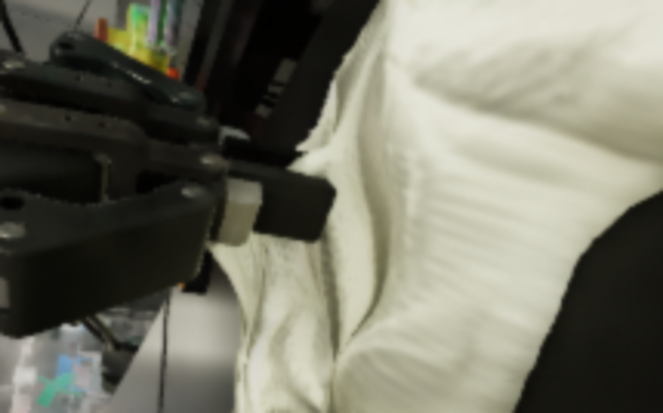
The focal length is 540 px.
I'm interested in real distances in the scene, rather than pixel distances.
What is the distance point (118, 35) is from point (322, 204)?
56.1 cm

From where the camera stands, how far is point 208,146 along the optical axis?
0.179 m

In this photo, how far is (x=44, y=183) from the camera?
13.5 centimetres

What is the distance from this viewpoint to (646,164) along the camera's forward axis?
0.391ft

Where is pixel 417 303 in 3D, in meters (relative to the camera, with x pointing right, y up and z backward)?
(0.021, -0.028, -0.147)

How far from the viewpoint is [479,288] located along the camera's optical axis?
13.9 centimetres

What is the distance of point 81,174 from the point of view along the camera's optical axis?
0.468 feet

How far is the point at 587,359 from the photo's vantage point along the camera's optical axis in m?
0.125

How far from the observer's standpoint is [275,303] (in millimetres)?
247

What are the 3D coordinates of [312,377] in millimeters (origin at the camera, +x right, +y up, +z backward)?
(-8, -66, -198)

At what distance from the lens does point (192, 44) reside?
0.477 metres

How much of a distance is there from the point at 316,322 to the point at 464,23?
121 millimetres

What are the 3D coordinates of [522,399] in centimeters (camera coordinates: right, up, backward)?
(4.7, -5.0, -13.8)

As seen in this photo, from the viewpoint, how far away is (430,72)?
0.142 meters
